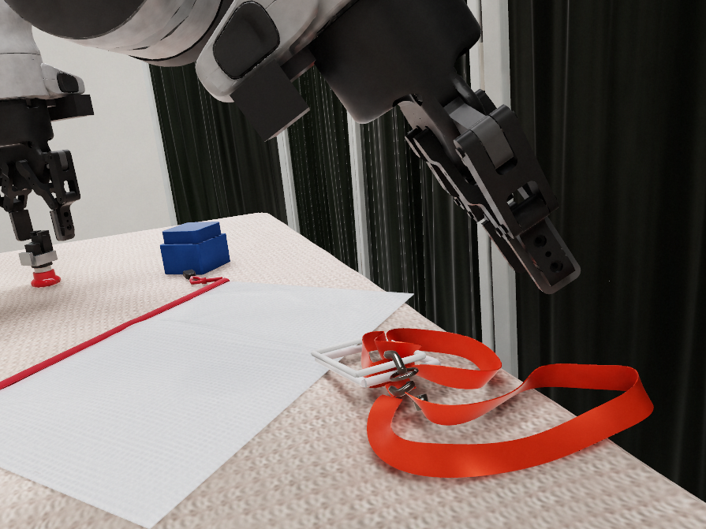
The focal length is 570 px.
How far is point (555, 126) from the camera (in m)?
0.507
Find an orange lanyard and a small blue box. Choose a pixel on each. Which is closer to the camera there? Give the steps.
Orange lanyard: pixel (409, 454), depth ≈ 25.7 cm
Small blue box: pixel (179, 241), depth ≈ 67.6 cm
Compare the depths: 25.7 < 67.6
Closer to the camera: orange lanyard
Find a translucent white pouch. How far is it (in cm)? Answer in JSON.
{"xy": [186, 374], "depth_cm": 38.9}
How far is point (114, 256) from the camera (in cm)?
84.8
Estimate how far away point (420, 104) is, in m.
0.266
